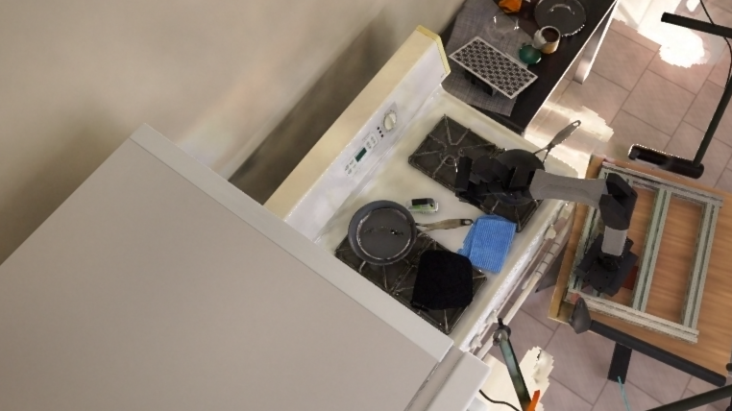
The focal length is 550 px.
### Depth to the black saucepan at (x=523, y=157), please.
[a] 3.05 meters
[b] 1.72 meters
b

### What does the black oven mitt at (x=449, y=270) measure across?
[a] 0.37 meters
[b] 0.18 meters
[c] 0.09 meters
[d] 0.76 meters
b

